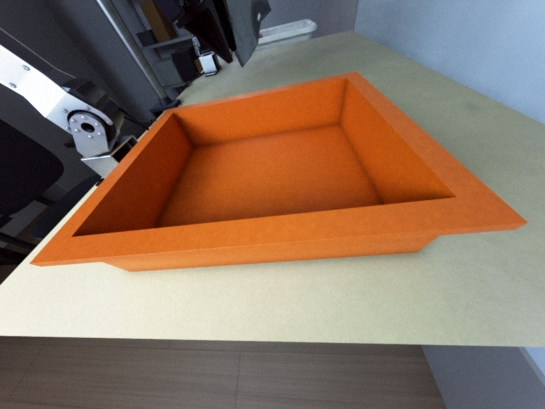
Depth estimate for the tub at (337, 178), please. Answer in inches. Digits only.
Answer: 9.1
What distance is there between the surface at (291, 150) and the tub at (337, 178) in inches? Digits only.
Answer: 3.9
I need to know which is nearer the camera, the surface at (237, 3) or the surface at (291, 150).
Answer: surface at (291, 150)
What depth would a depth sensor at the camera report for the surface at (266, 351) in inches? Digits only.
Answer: 30.9
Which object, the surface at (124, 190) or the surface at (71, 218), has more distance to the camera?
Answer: surface at (124, 190)
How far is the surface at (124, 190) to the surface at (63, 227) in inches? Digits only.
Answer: 2.3
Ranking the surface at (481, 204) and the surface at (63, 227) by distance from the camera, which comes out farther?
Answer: surface at (63, 227)
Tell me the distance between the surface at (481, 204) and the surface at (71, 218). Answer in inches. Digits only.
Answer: 13.1
